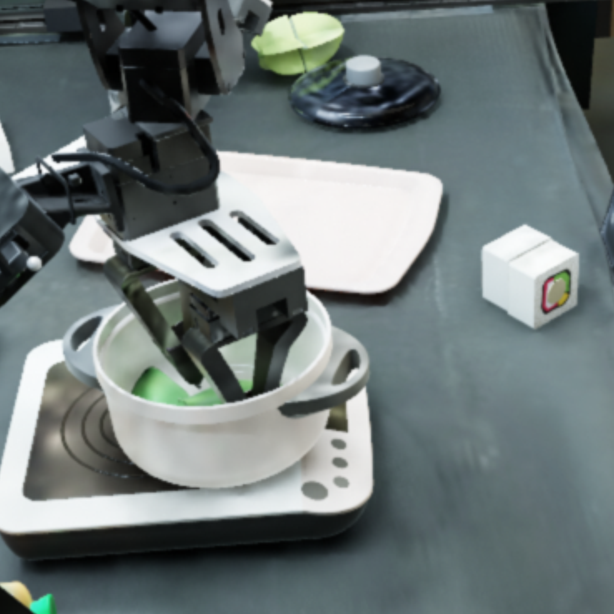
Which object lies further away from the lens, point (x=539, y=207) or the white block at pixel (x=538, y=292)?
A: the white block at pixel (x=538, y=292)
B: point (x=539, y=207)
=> B: point (x=539, y=207)
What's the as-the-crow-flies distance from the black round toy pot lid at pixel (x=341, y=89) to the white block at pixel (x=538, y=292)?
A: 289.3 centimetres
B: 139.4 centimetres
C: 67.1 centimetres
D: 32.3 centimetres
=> D: 32.3 centimetres
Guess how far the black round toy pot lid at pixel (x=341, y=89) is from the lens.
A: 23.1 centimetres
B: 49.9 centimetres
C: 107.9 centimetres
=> C: 107.9 centimetres
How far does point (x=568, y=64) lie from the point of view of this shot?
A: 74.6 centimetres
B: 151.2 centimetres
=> B: 151.2 centimetres
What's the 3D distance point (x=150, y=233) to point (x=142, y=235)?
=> 0.4 centimetres
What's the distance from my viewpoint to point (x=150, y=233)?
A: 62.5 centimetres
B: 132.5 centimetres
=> A: 62.5 centimetres
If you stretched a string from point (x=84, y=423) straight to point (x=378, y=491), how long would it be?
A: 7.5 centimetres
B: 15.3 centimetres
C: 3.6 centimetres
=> B: 15.3 centimetres
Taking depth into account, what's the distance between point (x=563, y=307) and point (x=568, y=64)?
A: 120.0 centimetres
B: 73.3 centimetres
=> B: 73.3 centimetres
